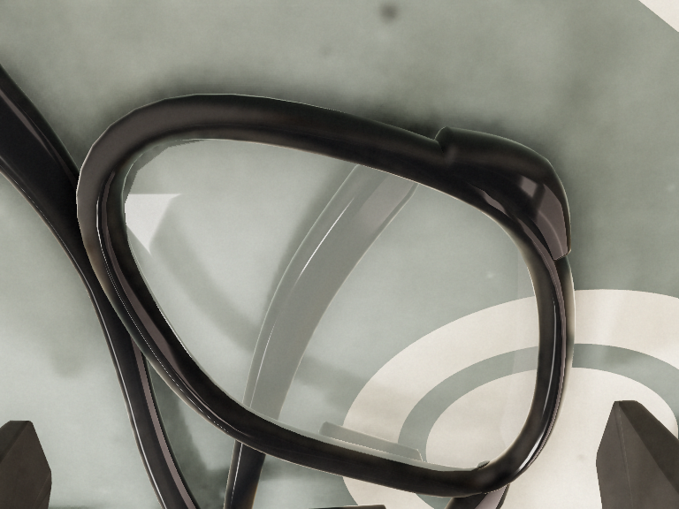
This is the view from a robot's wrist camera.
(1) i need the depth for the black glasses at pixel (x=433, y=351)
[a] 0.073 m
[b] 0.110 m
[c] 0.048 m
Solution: b
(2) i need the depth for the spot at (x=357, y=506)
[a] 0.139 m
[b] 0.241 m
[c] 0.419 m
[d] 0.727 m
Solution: a
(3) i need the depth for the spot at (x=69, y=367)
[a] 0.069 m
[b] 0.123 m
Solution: b
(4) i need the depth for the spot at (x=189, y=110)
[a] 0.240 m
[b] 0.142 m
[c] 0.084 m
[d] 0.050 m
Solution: c
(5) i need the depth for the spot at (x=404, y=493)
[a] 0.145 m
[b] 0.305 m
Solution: a
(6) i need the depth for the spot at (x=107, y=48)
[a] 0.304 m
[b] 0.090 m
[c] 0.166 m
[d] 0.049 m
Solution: b
